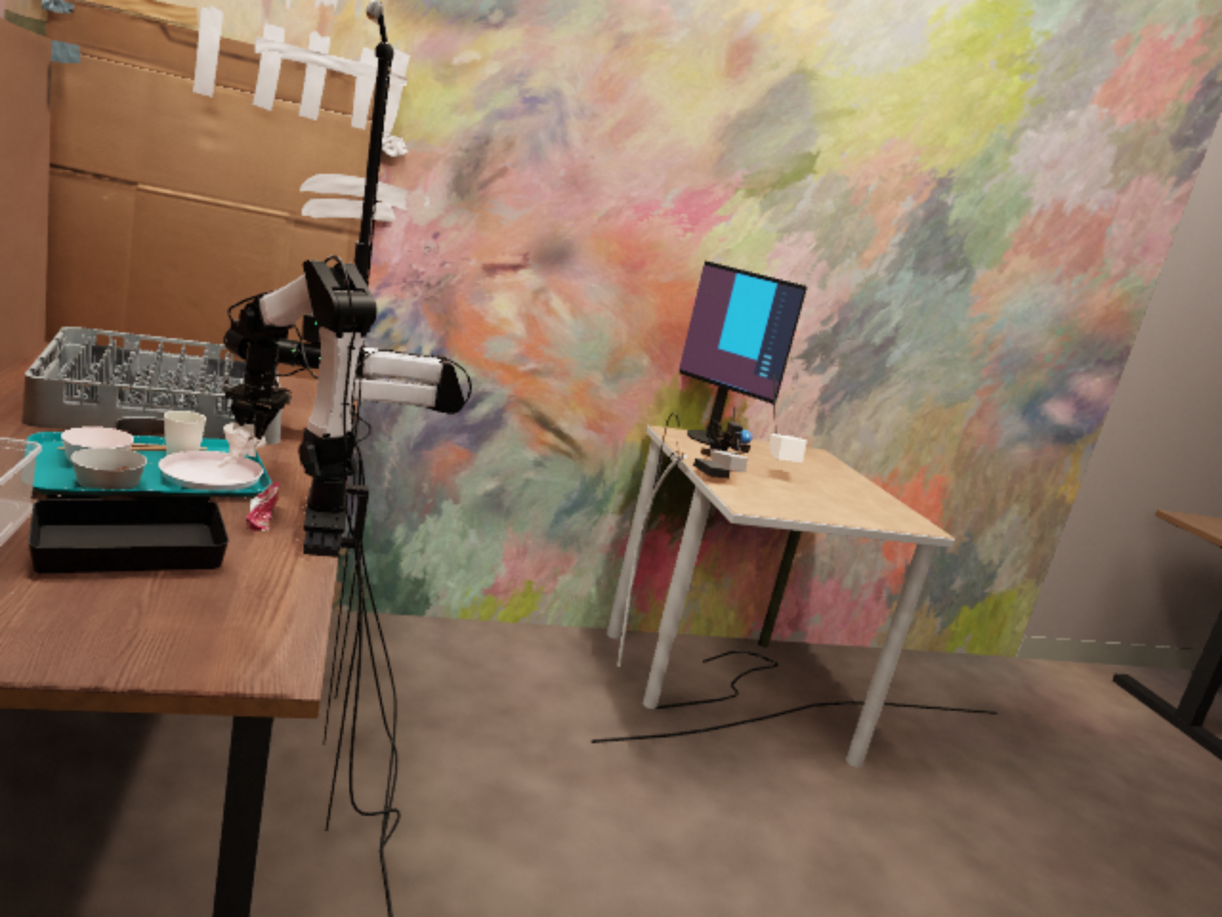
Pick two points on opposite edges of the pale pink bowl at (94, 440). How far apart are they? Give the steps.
Actual size ~ 12.4 cm
Opposite edges: (63, 446), (129, 433)
Size in the image = sqrt((129 - 63)**2 + (446 - 433)**2) = 67 px
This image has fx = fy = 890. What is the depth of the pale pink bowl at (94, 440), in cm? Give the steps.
Depth = focal length * actual size / size in the image = 890 * 12.4 / 67 = 164.7 cm
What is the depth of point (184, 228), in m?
2.396
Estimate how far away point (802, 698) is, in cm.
296.5
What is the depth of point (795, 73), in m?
2.674
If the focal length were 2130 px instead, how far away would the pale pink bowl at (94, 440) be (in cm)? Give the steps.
Depth = focal length * actual size / size in the image = 2130 * 12.4 / 67 = 394.2 cm
